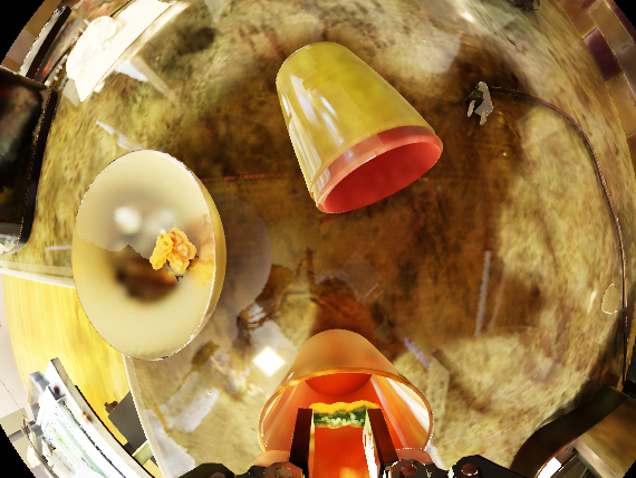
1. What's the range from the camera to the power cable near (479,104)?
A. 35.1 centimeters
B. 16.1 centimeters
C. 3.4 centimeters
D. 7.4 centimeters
B.
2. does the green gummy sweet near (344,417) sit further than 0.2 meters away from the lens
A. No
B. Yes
A.
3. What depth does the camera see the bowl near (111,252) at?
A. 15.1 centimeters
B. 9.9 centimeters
A.
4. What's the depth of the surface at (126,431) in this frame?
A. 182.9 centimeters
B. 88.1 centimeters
B.
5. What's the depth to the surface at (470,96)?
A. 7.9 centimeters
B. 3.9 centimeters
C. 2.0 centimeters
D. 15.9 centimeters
D.
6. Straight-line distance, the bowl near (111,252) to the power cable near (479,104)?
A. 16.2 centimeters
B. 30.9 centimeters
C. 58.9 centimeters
B.
